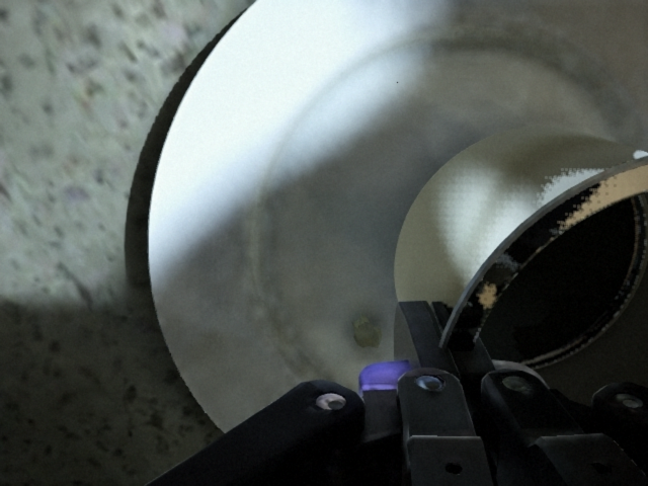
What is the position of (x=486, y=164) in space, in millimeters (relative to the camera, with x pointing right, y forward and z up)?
(45, 187, 22)

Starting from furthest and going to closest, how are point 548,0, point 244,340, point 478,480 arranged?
point 244,340
point 548,0
point 478,480

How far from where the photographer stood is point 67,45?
22.1 cm

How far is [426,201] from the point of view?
0.20 meters

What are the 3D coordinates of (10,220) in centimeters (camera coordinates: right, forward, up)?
(-10.9, 23.7, 0.8)

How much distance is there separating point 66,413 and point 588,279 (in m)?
0.20

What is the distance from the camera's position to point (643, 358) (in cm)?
21.1

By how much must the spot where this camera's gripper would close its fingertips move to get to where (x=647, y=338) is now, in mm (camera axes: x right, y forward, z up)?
(76, 44, -7)

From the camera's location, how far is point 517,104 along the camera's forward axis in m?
0.24

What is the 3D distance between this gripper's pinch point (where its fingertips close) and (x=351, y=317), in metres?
0.09

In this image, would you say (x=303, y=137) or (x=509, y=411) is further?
(x=303, y=137)

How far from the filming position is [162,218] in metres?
0.22

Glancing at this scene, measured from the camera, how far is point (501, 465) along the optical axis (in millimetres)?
115

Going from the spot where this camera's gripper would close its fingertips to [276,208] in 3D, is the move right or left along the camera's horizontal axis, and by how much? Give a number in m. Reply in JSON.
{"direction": "left", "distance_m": 0.042}

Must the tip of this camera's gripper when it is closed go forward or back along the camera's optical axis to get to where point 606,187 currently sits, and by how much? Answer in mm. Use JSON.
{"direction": "back", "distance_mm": 37}

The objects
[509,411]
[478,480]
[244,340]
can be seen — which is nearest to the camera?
[478,480]

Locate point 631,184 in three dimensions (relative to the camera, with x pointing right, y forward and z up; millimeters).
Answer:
(60, 133, 11)

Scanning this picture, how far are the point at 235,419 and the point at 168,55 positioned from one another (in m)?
0.13

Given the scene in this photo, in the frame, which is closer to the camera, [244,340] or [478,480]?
[478,480]

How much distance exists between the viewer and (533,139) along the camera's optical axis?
0.622 ft

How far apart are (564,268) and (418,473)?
0.15 metres

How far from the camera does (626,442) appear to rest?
0.386 feet

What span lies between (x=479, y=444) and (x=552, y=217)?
5.4 centimetres

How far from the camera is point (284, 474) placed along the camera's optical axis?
0.10 metres

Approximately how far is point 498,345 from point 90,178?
0.15 meters

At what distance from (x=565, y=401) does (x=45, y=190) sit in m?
0.18

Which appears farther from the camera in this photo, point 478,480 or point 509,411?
point 509,411
